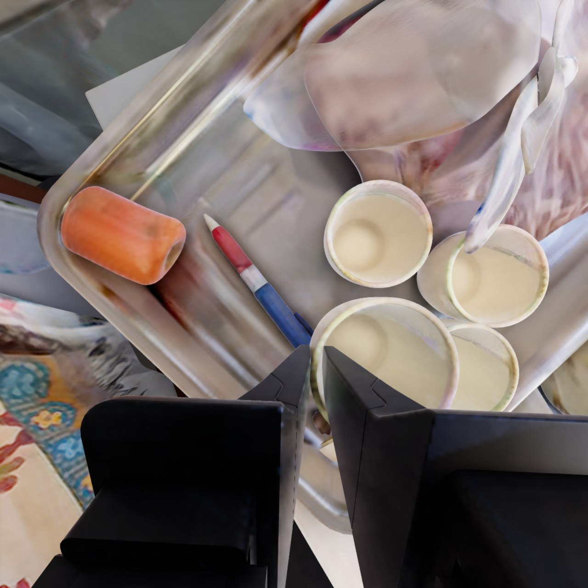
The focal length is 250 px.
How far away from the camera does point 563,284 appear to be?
17.7 centimetres

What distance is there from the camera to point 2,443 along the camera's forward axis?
263 millimetres

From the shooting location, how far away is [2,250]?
0.311 m

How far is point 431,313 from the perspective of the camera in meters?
0.094

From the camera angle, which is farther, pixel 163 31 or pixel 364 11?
pixel 163 31

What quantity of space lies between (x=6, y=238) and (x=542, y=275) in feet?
1.765

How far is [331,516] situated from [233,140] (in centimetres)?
25.9

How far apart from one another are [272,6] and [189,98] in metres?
0.074

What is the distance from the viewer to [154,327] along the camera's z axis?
0.159 meters

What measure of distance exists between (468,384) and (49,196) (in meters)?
0.283

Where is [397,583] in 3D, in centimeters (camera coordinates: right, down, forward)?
(1.8, 4.9, 4.3)

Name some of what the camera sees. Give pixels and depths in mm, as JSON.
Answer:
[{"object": "cup", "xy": [386, 254], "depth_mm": 173}, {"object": "pen", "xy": [290, 329], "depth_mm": 173}, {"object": "orange cylinder", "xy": [136, 241], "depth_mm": 138}]

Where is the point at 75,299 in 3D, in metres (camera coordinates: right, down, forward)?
(-0.326, 0.009, 0.377)

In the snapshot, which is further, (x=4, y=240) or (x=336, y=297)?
(x=4, y=240)

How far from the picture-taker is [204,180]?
0.181m

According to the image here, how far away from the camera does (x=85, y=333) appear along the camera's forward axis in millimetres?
318

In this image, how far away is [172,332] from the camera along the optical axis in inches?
6.57

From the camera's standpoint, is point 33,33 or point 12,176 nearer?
point 33,33
